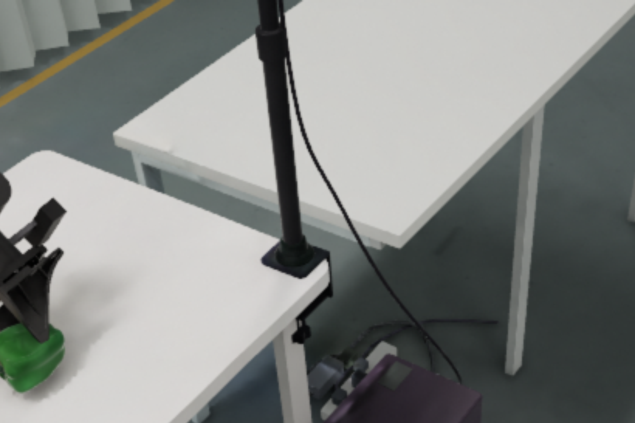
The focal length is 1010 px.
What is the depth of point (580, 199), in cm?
269.5
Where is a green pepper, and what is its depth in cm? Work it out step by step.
Pixel: (16, 343)
Edge pixels: (1, 331), (47, 377)
Span in the image = sqrt((47 - 1)^2 + (377 - 331)^2) = 65 px
Real span ≈ 8.0 cm
Distance from the camera = focal length * real span / span in the image = 1010 * 8.0 / 65 = 124.3 cm
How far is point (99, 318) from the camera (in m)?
1.343
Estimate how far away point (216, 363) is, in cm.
124.9
